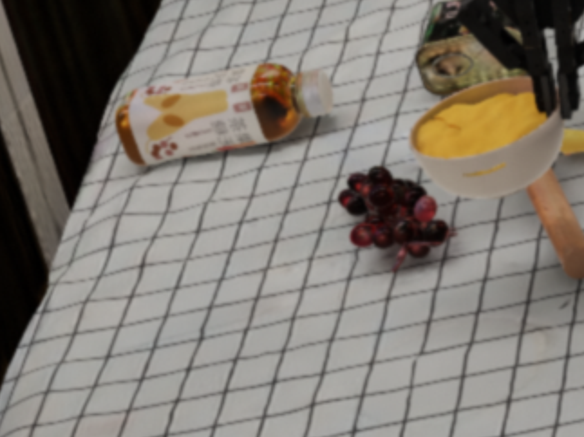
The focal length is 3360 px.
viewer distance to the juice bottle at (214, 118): 283 cm.
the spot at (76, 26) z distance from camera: 336 cm.
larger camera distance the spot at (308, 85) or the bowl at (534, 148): The spot at (308, 85).
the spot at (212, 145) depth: 284 cm.
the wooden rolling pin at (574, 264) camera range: 244 cm.
